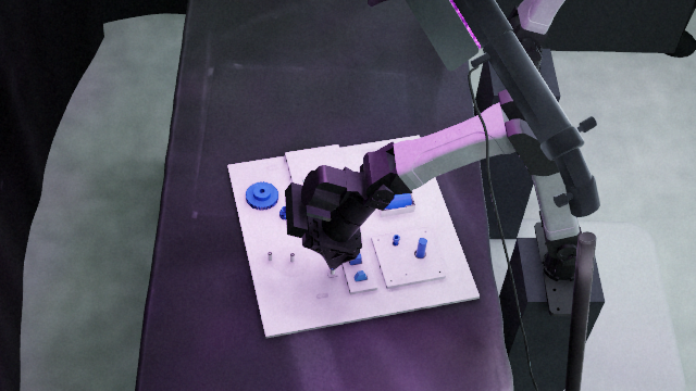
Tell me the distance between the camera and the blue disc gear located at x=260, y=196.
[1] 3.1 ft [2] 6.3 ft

[2]

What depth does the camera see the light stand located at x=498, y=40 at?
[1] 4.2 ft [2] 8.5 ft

[1]

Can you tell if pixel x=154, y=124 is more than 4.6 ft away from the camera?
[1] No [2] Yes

[2]

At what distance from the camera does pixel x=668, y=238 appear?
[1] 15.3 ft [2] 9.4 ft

[2]

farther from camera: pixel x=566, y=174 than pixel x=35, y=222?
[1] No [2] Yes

[1]

